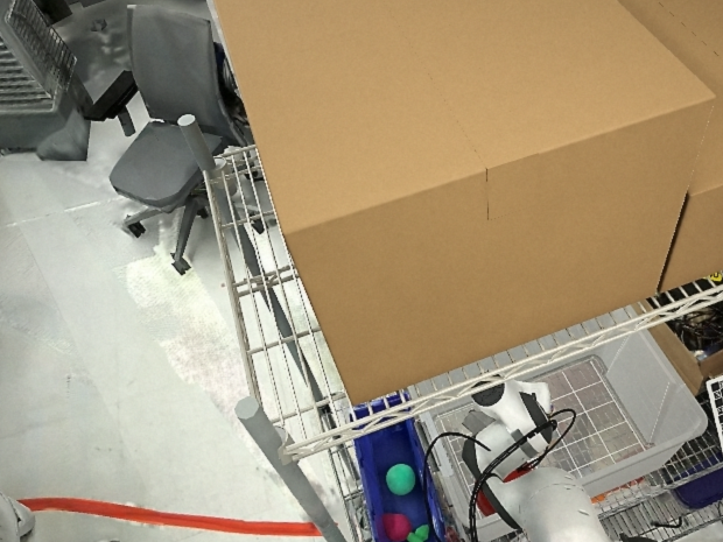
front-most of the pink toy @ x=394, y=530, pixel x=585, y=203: pixel x=585, y=203
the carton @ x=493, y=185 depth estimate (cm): 56
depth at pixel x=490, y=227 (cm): 60
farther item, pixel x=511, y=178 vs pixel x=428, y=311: pixel x=428, y=311
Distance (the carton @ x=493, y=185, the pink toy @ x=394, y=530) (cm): 108
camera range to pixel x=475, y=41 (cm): 66
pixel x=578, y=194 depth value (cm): 60
